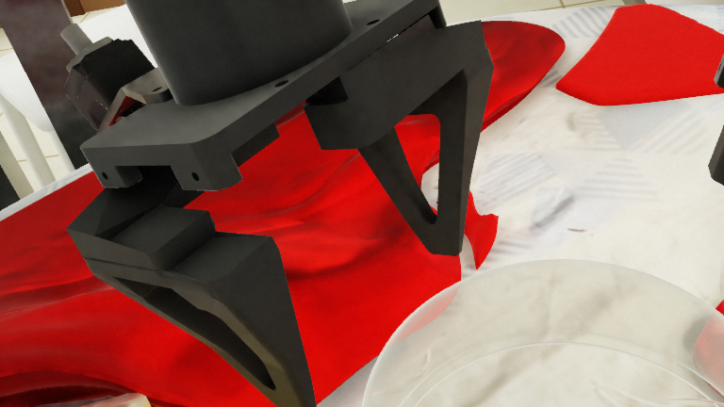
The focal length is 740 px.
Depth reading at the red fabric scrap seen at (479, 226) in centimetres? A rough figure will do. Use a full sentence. The photo places the red fabric scrap seen at (479, 226) at a depth of 36 centimetres.
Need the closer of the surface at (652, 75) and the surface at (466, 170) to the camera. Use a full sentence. Of the two, the surface at (652, 75) and the surface at (466, 170), the one nearest the camera is the surface at (466, 170).
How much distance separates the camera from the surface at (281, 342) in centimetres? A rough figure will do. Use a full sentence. From the lens, the surface at (281, 342) is about 20 centimetres away.
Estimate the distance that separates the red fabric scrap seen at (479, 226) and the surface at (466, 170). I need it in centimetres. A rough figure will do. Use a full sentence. A string stretched from the red fabric scrap seen at (479, 226) to the surface at (466, 170) would measure 11 centimetres.
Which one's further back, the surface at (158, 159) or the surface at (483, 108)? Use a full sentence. Seen from the camera, of the surface at (158, 159) and the surface at (483, 108) the further one is the surface at (483, 108).
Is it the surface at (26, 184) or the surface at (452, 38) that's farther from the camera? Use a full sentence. Of the surface at (26, 184) and the surface at (452, 38), the one sitting further away is the surface at (26, 184).
